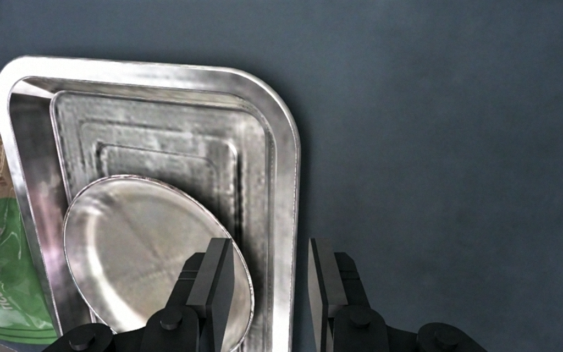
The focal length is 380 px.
Input: How do the spot at <109, 261> and the spot at <323, 285> compare, which is closer to the camera?
1: the spot at <323, 285> 2: the spot at <109, 261>
Output: 1
Input: Depth of the spot at <398, 314> from the viewer?
1: 20.6 cm 2: 29.0 cm
Output: 1
Input: Farther one, the spot at <4, 70> or the spot at <227, 251>?
1: the spot at <4, 70> 2: the spot at <227, 251>
Output: 1
Input: How far into the scene is the spot at <430, 269>, counting from the camera?
1: 10.2 cm 2: 19.1 cm 3: 5.4 cm
Output: 2
Input: How far from the camera would you say the spot at <119, 82> is?
1: 18.4 cm 2: 30.7 cm 3: 51.3 cm
Output: 1
Input: Estimate the distance that separates the spot at <227, 251> and the spot at <109, 261>.
1: 17.1 cm 2: 11.3 cm
Output: 1
